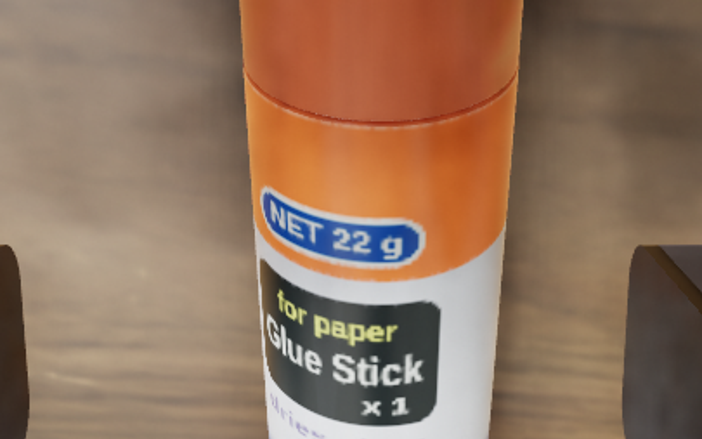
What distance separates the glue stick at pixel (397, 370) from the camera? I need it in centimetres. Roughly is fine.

Estimated at 12 cm.

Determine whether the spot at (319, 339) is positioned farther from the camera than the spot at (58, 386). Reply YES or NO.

NO.

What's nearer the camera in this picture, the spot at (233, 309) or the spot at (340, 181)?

Closer: the spot at (340, 181)

